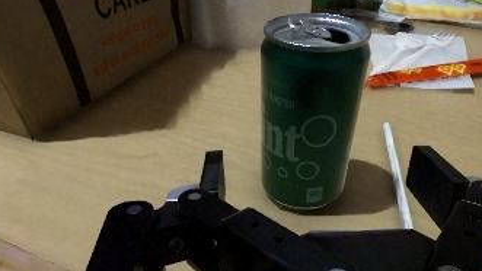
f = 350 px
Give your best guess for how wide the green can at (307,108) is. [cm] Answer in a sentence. The span of the green can at (307,108) from edge to edge is 5.4 centimeters.
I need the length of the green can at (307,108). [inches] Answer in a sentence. In the real world, the longest dimension of the green can at (307,108) is about 4.4 inches.
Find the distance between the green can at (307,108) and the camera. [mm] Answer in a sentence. The estimated depth of the green can at (307,108) from the camera is 174 millimeters.
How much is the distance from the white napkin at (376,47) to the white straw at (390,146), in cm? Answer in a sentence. The vector from the white napkin at (376,47) to the white straw at (390,146) has a length of 23.3 centimeters.
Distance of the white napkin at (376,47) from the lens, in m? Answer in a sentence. The z-distance from the camera to the white napkin at (376,47) is 0.449 meters.
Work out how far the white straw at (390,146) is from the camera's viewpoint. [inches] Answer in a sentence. The white straw at (390,146) has a depth from the camera of 10.7 inches.
